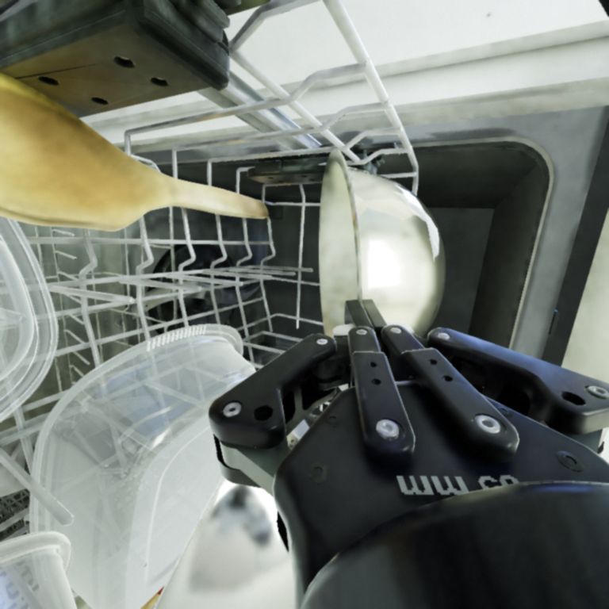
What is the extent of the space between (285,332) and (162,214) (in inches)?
23.18

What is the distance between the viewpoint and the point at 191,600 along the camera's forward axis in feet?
0.591

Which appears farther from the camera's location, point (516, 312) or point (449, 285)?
point (449, 285)

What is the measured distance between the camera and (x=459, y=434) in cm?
7.4

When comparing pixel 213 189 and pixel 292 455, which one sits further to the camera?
pixel 213 189

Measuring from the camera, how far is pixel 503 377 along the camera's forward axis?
0.103 metres

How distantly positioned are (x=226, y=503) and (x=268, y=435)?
15.9cm

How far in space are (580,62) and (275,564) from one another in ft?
1.394

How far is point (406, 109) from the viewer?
0.929 feet

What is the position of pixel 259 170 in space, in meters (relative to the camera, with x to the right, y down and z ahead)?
(-0.046, -0.139, 0.297)

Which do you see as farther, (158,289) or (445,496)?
(158,289)

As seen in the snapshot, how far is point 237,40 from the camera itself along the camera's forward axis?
0.360 ft

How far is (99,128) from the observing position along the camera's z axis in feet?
1.597

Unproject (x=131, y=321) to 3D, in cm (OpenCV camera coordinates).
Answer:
(-35.1, 3.5, 58.2)

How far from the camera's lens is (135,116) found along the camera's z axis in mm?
421

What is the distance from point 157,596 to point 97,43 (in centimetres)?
46.1

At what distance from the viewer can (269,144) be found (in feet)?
1.200
